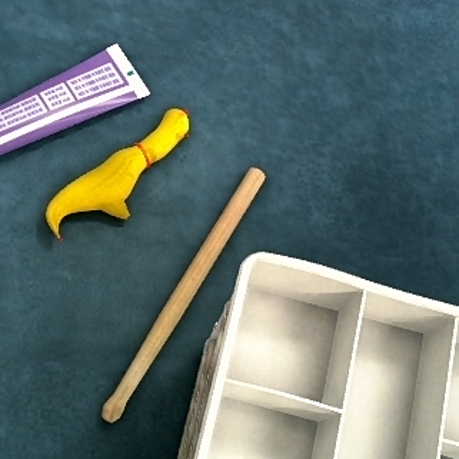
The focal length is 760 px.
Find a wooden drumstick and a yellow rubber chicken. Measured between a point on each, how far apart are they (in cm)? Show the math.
Wooden drumstick: pixel (169, 315), depth ≈ 57.4 cm
Yellow rubber chicken: pixel (116, 170), depth ≈ 59.4 cm
Gap in the image plane ≈ 11.8 cm
Depth gap = 59.4 - 57.4 = 2.0 cm
Total distance = sqrt(gap in the image plane^2 + depth gap^2) = sqrt(11.8^2 + 2.0^2) = 12.0 cm
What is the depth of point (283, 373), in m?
0.390
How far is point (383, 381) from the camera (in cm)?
39.2
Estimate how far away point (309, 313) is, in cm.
40.1
